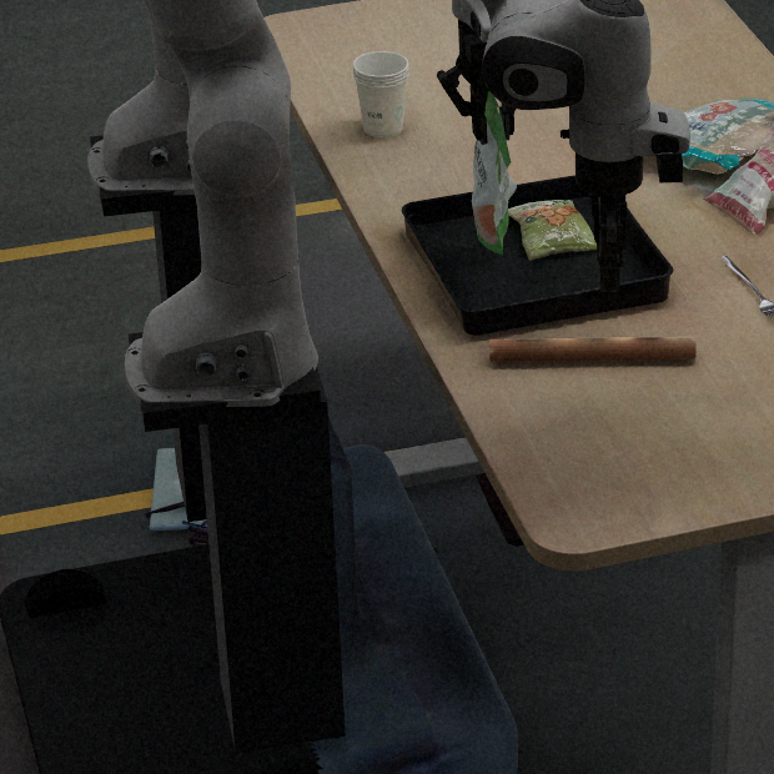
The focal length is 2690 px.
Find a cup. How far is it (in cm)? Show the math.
Location: (392, 60)
Endpoints: (353, 64), (408, 64)
Span in pixels = 408 - 353 = 55 px
True span ≈ 7.4 cm
Distance = focal length * true span / span in pixels = 2690 * 7.4 / 55 = 361.9 cm
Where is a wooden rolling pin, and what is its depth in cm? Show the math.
Location: (498, 351)
Endpoints: (489, 350), (696, 347)
Span in pixels = sqrt((696 - 489)^2 + (350 - 347)^2) = 207 px
True span ≈ 24.6 cm
Distance = focal length * true span / span in pixels = 2690 * 24.6 / 207 = 319.7 cm
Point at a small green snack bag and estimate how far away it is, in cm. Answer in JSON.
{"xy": [553, 230], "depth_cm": 340.6}
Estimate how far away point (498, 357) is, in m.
3.190
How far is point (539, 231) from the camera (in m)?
3.405
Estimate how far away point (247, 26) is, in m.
2.889
